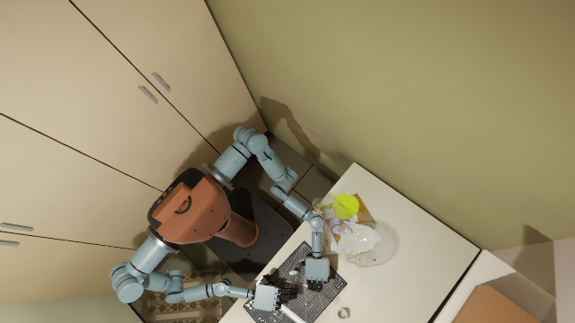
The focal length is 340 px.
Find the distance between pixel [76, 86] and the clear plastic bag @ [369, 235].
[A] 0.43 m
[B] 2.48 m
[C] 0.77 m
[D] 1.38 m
[D]

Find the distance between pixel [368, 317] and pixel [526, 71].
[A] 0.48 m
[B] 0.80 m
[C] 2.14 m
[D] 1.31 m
[D]

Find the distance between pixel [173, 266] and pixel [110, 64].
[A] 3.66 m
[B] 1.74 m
[B]

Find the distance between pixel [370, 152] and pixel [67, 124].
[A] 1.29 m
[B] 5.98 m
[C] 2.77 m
[A]

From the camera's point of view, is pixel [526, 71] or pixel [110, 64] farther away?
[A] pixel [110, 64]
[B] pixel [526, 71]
[A]

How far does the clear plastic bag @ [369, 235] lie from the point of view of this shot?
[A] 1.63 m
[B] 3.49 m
[A]

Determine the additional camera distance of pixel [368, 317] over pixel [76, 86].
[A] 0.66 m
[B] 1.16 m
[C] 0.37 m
[C]

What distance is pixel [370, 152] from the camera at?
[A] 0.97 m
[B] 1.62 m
[B]

